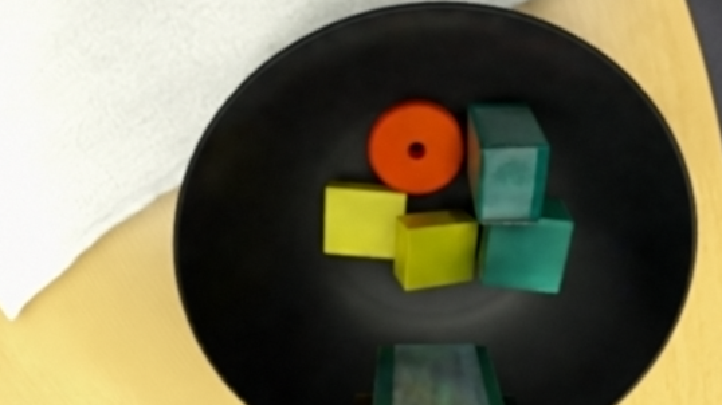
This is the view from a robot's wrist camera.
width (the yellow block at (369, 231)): 2.9 cm
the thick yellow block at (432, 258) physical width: 3.2 cm
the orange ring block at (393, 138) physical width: 3.6 cm
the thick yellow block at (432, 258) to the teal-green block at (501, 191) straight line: 4.2 cm
